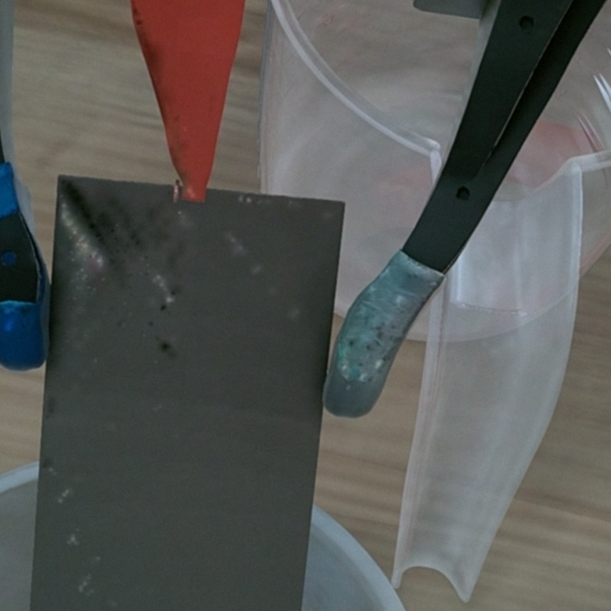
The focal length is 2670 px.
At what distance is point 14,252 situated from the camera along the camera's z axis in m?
0.400

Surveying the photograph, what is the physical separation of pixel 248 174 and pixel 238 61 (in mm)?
32

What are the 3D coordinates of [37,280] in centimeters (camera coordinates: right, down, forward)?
(-4.0, -0.4, 40.1)

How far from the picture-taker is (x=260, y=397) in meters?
0.419

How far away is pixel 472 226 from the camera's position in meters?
0.400

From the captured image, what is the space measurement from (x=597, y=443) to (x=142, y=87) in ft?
0.429

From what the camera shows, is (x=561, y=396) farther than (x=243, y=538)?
Yes

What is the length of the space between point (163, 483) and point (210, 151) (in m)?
0.056

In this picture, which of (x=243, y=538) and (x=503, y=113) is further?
(x=243, y=538)

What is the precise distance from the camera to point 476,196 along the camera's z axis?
401 mm

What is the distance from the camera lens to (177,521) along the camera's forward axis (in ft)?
1.403

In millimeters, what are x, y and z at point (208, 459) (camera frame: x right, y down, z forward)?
(-15, 24, 423)

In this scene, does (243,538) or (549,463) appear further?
(549,463)

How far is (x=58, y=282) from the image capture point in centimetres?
41.2

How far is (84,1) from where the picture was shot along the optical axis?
610 mm

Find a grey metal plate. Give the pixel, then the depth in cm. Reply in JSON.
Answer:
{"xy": [221, 524], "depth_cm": 42.8}

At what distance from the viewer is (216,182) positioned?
58.4 centimetres

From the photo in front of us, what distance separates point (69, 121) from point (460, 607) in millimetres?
143
